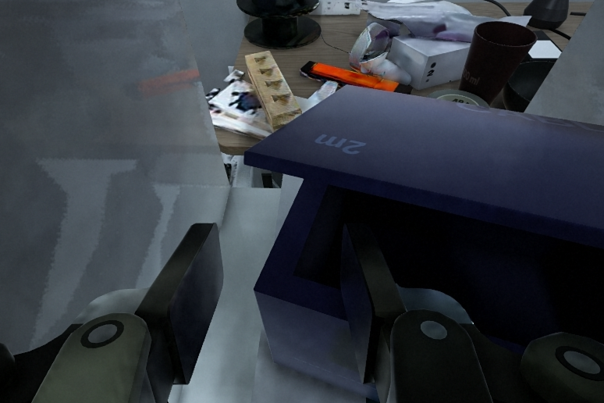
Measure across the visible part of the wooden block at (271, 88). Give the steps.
True size ~ 6.5 cm
Opposite edges: (256, 95), (286, 82)
Size in pixels = sqrt((286 - 256)**2 + (95 - 82)**2) = 33 px
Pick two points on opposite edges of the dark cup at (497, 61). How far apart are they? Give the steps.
True size ~ 8.4 cm
Opposite edges: (471, 42), (513, 73)
Size in pixels = sqrt((513 - 471)**2 + (73 - 42)**2) = 52 px
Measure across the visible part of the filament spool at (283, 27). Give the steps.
True size ~ 19.8 cm
Opposite edges: (244, 29), (319, 26)
Size in pixels = sqrt((319 - 244)**2 + (29 - 26)**2) = 75 px
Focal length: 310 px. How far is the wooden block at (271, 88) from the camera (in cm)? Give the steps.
Distance from the camera = focal length * true size / size in pixels = 310 * 6.5 / 33 = 61.1 cm
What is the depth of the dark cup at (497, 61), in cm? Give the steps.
Distance from the camera = focal length * true size / size in pixels = 310 * 8.4 / 52 = 50.1 cm
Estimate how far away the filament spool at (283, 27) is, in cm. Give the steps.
Distance from the camera = focal length * true size / size in pixels = 310 * 19.8 / 75 = 81.8 cm
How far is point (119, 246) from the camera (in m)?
0.161
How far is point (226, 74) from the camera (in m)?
1.117
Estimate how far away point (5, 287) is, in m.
0.102
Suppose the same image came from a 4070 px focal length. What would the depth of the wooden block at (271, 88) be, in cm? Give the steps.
Distance from the camera = focal length * true size / size in pixels = 4070 * 6.5 / 33 = 801.7 cm
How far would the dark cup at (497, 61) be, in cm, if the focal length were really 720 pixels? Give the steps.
Distance from the camera = focal length * true size / size in pixels = 720 * 8.4 / 52 = 116.3 cm
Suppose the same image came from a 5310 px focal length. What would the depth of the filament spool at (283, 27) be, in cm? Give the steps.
Distance from the camera = focal length * true size / size in pixels = 5310 * 19.8 / 75 = 1401.8 cm
